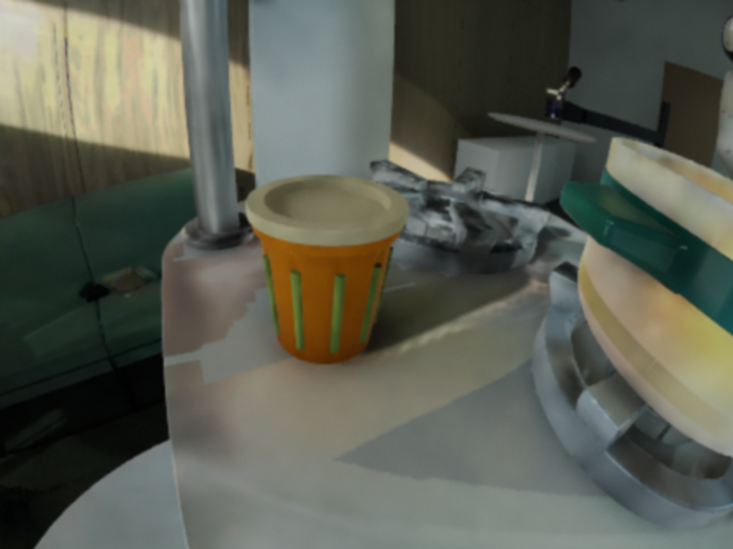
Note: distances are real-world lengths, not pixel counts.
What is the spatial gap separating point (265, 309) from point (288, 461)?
0.239ft

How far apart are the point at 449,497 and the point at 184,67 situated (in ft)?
0.690

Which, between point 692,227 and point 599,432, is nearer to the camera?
point 692,227

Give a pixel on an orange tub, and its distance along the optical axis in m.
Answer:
(326, 309), 0.111 m

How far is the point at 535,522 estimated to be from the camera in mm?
79

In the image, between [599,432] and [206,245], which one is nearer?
[599,432]

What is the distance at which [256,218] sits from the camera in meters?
0.097

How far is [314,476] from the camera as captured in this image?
0.089m

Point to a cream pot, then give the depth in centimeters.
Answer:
[656,293], 7.3 centimeters

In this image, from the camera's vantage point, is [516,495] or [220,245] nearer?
[516,495]

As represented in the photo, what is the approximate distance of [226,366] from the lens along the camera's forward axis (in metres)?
0.120

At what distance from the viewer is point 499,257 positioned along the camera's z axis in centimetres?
18.9

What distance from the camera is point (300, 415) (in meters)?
0.107

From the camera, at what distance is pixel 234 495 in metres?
0.080

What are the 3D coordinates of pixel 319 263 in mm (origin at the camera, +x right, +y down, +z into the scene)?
(-13, -3, 101)

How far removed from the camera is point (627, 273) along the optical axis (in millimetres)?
84

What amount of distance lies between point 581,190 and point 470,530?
0.092 meters

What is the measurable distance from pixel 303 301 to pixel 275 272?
0.041ft

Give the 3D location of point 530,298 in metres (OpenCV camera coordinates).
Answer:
(0.085, 0.012, 0.176)
